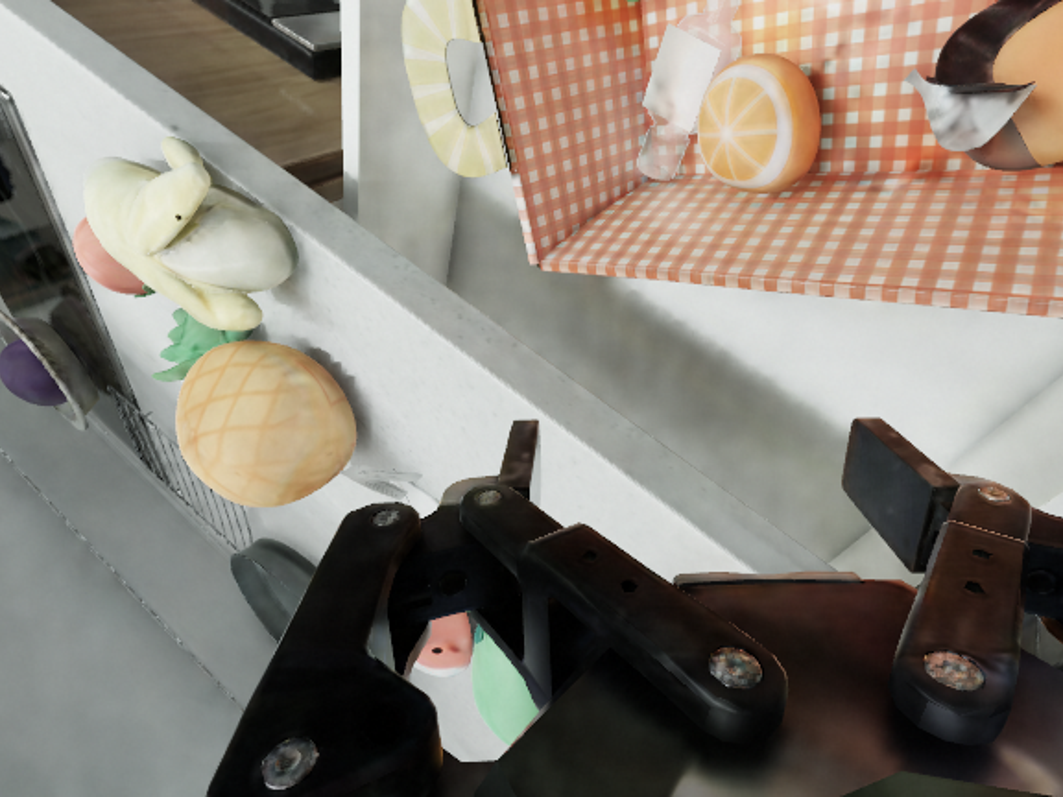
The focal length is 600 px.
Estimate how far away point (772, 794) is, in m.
0.06
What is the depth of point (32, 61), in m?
0.38
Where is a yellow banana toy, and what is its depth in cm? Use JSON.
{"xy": [216, 272], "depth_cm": 28.6}
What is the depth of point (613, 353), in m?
0.44
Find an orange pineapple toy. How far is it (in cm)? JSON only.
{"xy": [301, 430], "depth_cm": 31.5}
